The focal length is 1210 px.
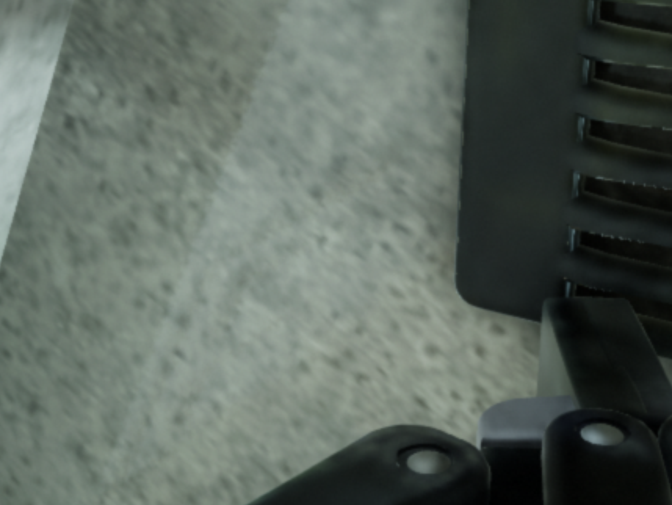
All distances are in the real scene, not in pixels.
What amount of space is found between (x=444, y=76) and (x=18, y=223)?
0.102m

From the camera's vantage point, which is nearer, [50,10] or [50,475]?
[50,10]

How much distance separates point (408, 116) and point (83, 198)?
7.4 cm

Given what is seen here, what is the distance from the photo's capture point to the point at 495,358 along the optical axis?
7.52 inches

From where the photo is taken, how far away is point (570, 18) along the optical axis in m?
0.160

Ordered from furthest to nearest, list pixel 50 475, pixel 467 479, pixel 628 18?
pixel 50 475 > pixel 628 18 > pixel 467 479

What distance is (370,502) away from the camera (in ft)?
0.367

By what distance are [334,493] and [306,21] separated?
9.7 cm

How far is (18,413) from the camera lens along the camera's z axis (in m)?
0.260

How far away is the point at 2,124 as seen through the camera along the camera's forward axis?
0.220 m

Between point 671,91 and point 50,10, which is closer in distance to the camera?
point 671,91

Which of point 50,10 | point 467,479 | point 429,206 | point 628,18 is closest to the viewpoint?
point 467,479

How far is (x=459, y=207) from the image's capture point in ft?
0.589

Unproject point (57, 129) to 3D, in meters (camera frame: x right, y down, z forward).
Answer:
(-0.052, -0.023, 0.227)

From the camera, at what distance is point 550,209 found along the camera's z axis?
171 mm

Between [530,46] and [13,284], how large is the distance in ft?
0.422

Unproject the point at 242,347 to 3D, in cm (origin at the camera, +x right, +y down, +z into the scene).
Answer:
(-1.7, 1.7, 22.0)

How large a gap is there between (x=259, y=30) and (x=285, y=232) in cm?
3.4

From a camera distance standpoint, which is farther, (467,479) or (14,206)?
(14,206)

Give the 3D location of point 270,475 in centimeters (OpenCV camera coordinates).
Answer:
(-1.2, 4.1, 22.6)

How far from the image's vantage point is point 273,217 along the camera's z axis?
0.206 meters

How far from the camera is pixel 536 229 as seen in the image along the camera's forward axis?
0.570 ft

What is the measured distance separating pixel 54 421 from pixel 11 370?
0.014 m
